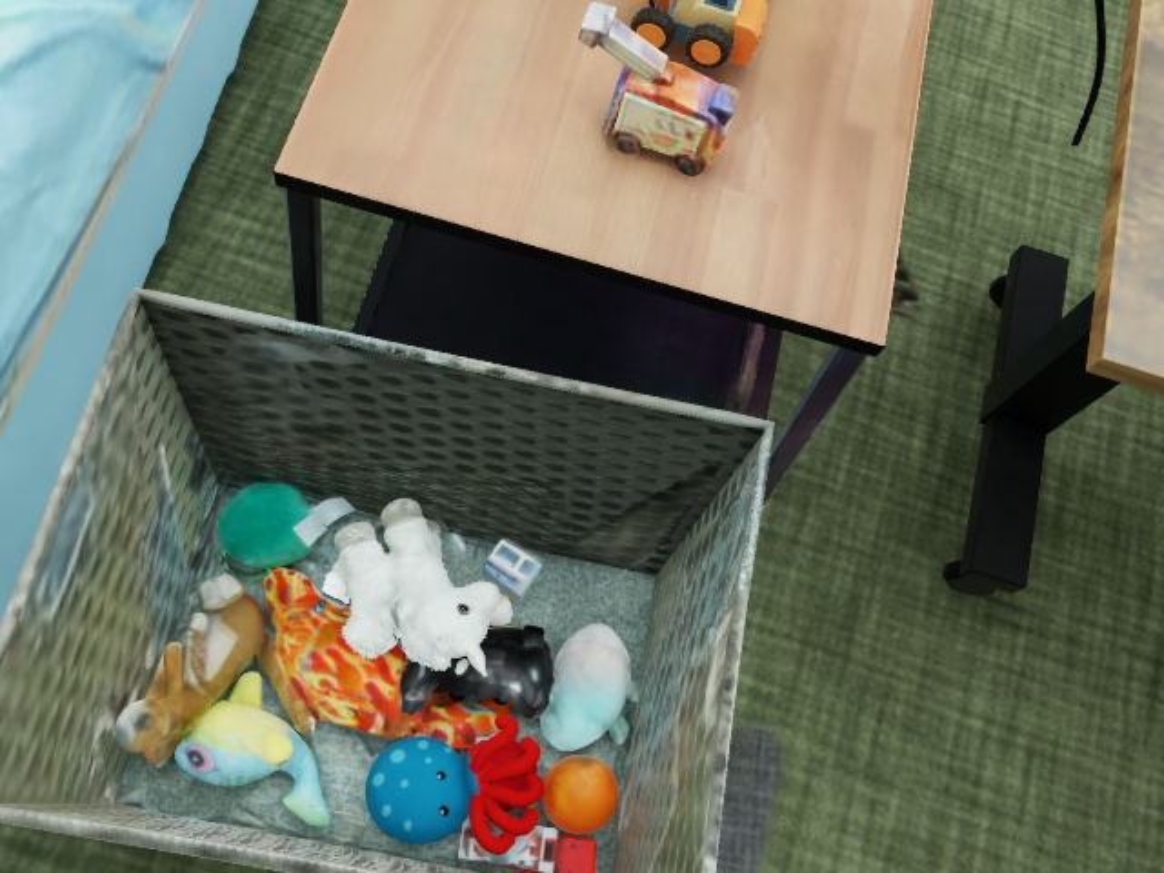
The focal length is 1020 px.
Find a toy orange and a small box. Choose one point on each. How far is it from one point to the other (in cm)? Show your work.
Toy orange: pixel (581, 786), depth ~ 95.1 cm
Small box: pixel (511, 575), depth ~ 104.6 cm
Difference across the image ~ 19.7 cm
Depth difference = 104.6 - 95.1 = 9.5 cm
Total distance = sqrt(difference across the image**2 + depth difference**2) = sqrt(19.7**2 + 9.5**2) = 21.9 cm
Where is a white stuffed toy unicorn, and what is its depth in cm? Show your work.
Location: (408, 604)
Opposite edges: (333, 569), (500, 598)
Apparent size = sqrt((500 - 333)**2 + (598 - 569)**2) = 169 px
Actual size ~ 17.3 cm
Distance = focal length * actual size / apparent size = 1020 * 17.3 / 169 = 104.4 cm
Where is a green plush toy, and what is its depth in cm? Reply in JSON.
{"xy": [270, 510], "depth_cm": 102.6}
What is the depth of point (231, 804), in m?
0.97
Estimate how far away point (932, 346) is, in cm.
128.1
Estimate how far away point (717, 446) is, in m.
0.85
